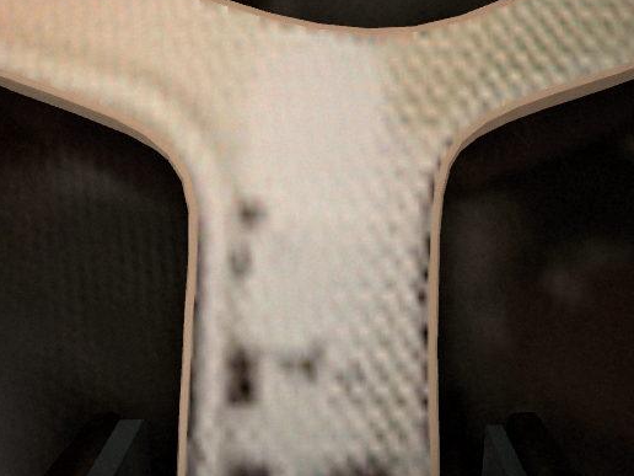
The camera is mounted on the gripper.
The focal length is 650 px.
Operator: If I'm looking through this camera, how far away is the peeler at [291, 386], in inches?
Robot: 2.8 inches.
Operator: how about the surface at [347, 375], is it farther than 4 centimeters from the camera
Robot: Yes.
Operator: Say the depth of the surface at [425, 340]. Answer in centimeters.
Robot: 7.2 centimeters.
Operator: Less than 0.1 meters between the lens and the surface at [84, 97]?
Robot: Yes.
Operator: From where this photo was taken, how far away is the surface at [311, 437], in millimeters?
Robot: 71 millimeters.
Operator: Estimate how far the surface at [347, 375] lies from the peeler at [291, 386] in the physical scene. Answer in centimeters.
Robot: 0.6 centimeters.
